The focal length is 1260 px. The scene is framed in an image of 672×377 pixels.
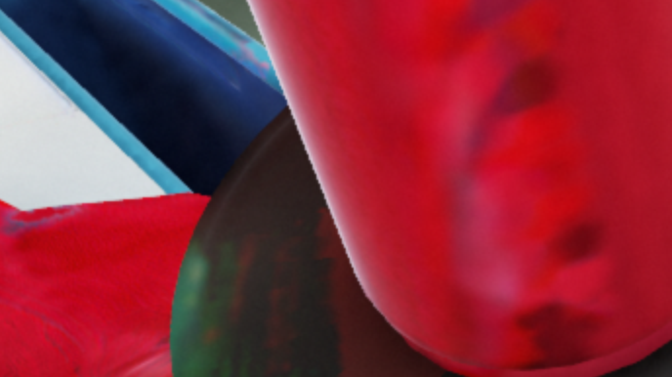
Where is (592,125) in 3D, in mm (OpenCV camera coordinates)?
(26, -6, 131)

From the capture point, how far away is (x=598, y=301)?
0.485ft

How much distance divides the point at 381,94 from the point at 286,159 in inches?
3.08

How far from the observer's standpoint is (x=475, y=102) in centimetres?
12.7

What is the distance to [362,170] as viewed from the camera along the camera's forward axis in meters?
0.14

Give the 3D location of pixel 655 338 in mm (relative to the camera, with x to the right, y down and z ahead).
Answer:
(39, 18, 158)

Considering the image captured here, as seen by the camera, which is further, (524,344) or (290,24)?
(524,344)

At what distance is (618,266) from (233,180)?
0.08 m

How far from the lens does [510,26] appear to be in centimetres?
12.1

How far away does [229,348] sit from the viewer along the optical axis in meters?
0.18

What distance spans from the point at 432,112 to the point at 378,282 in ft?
0.12

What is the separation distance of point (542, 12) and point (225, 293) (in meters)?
0.08

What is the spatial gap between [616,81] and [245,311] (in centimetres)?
7.5

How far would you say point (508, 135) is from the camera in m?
0.13

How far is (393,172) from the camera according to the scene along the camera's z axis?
0.14 metres

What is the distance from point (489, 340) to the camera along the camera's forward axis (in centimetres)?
15.4

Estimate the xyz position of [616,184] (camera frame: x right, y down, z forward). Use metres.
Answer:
(0.030, 0.000, 0.138)

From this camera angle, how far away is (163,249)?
0.51 m

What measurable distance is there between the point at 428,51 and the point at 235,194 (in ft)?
0.28
